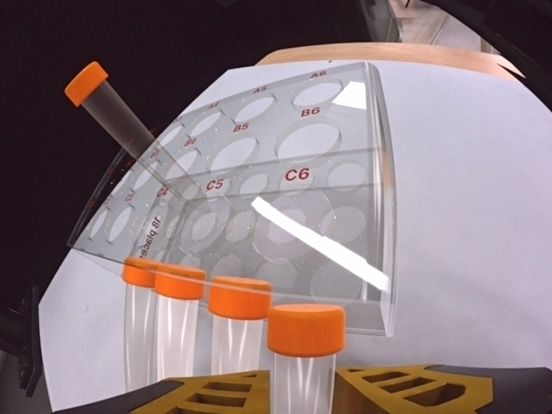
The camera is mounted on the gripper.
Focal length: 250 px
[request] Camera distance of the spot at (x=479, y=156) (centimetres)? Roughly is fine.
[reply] Its depth is about 11 cm.
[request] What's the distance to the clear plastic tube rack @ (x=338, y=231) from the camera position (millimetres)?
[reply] Estimated at 42 mm.
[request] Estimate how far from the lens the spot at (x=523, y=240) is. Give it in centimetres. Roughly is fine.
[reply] That's 7 cm.
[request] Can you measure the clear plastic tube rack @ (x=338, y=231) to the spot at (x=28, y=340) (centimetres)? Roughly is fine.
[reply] Roughly 46 cm in a straight line.
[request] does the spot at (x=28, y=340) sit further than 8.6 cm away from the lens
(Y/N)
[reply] Y
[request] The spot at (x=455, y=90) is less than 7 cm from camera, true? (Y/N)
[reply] N
